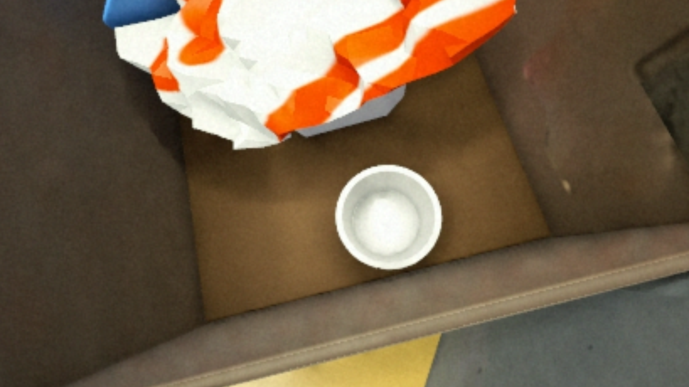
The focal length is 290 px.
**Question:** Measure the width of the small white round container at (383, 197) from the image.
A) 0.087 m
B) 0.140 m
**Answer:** A

